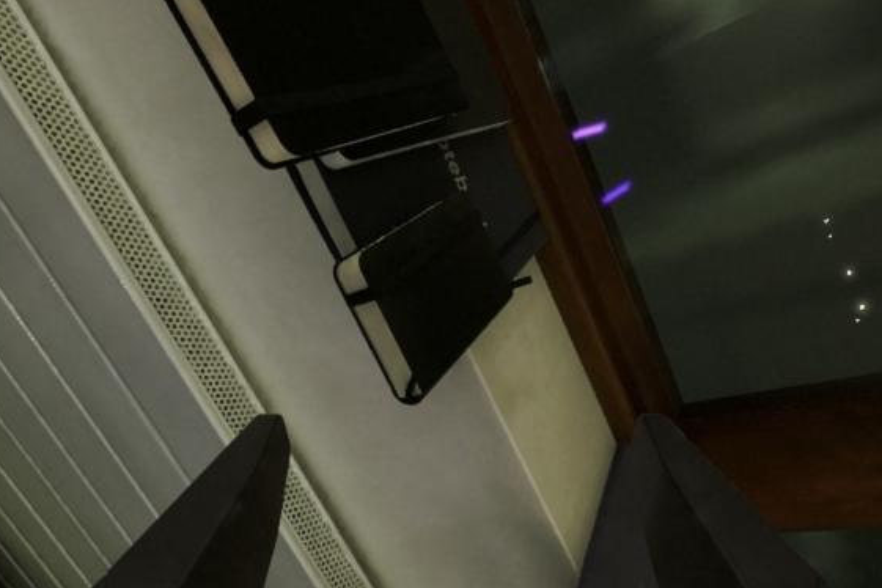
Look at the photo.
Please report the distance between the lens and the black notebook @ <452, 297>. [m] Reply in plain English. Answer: Relative to the camera, the black notebook @ <452, 297> sits at a depth of 0.28m.
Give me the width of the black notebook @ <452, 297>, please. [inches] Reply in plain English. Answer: For the black notebook @ <452, 297>, the width is 3in.
